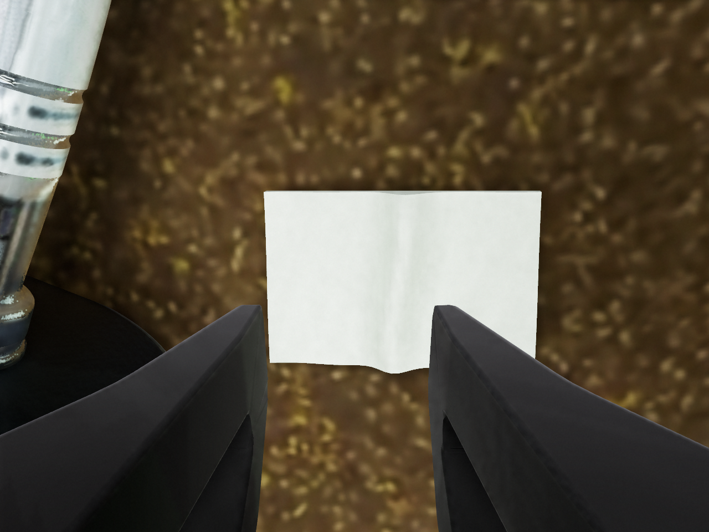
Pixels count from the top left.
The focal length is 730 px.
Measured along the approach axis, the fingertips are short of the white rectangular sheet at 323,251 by 103 mm.
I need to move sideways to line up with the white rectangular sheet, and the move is 8 mm to the left.
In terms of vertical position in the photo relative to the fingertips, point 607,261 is further up.
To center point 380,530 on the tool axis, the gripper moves 9 mm to the right and 126 mm down.
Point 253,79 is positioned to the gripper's left.
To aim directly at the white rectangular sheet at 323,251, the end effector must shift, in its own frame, down.
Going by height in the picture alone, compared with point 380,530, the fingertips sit higher.
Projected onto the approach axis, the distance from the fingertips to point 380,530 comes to 78 mm.
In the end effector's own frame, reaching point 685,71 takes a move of 86 mm to the right, 6 mm up and 111 mm forward.
